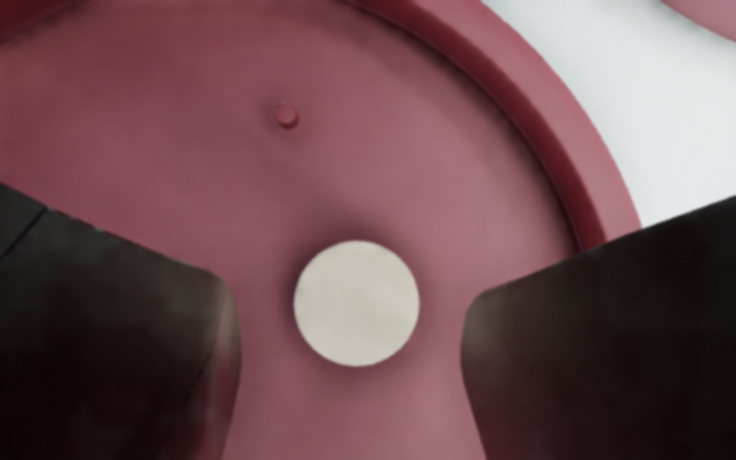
Query: Looking at this photo, what's the depth of pixel [66, 0], in cm?
Result: 9.9 centimeters
Query: what depth is pixel [627, 306] at
Use cm.
Result: 3.5 centimeters
Query: Pixel [331, 368] closer than 5 centimeters to the lens? Answer yes or no.
Result: no
Query: From the camera, how far is pixel [470, 250], in cm?
Result: 10.2 centimeters
Query: Could you estimate how far pixel [220, 43] is from the camera, in cm?
Result: 10.2 centimeters
